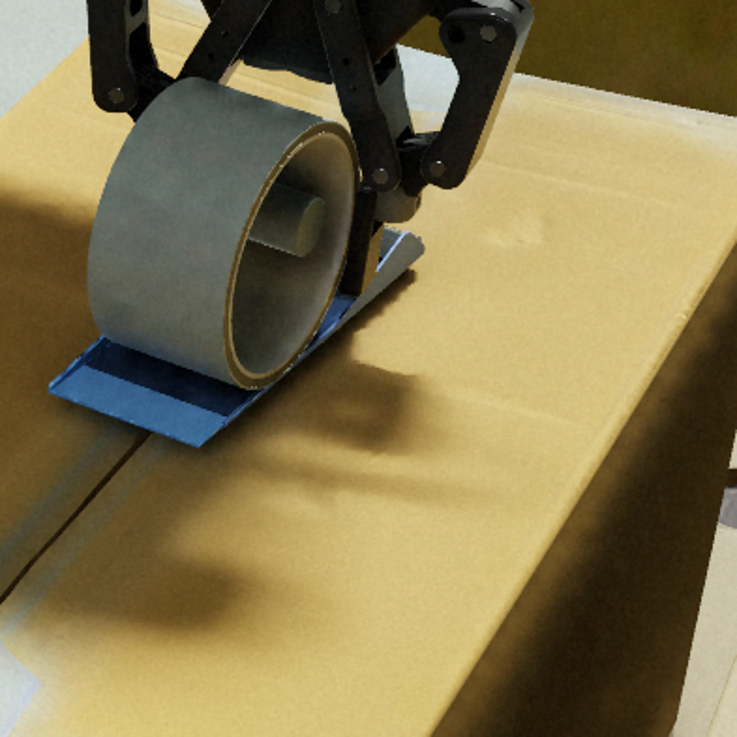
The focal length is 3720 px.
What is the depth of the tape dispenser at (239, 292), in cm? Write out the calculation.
True size ~ 10.7 cm
Edges: (189, 444), (300, 110)
Apparent size = sqrt((300 - 189)**2 + (444 - 110)**2) = 352 px
Distance = focal length * true size / apparent size = 3720 * 10.7 / 352 = 113.1 cm
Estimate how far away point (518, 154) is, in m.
1.321
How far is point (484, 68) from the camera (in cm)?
114.3
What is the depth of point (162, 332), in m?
1.135
